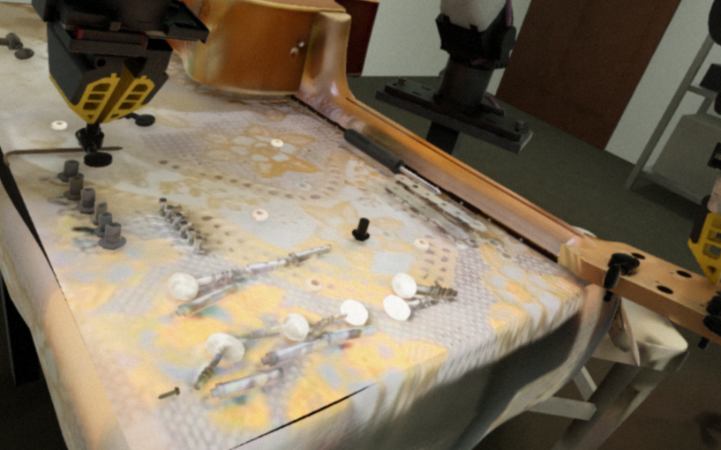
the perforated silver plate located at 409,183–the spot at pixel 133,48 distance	0.256 metres
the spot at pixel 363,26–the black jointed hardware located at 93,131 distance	0.417 metres
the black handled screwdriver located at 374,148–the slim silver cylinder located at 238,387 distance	0.323 metres
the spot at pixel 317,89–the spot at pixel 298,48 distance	0.048 metres
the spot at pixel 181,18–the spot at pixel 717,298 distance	0.415 metres
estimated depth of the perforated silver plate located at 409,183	0.491 metres
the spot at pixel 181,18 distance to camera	0.373 metres
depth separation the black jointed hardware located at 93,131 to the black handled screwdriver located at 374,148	0.135 metres
